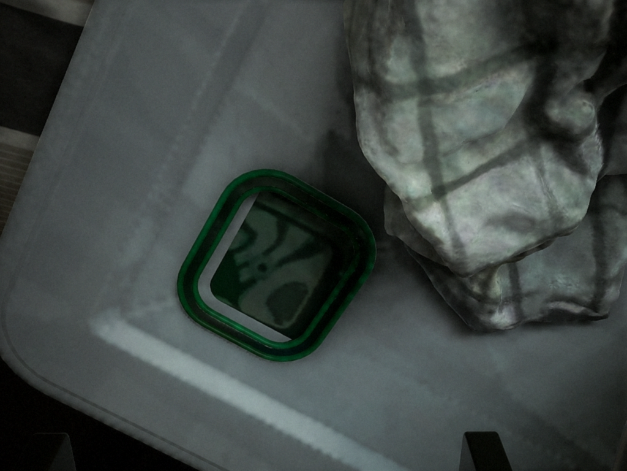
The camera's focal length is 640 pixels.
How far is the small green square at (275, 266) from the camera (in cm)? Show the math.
Physical span ≈ 7.8 cm
Opposite edges: (203, 225), (347, 307)
Span in the image = √((347 - 203)² + (307 - 225)²) = 166 px
Depth = focal length × physical span / span in the image = 640 × 7.8 / 166 = 30.1 cm
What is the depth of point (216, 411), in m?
0.325
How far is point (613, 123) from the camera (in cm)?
21.7
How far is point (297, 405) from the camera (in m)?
0.329
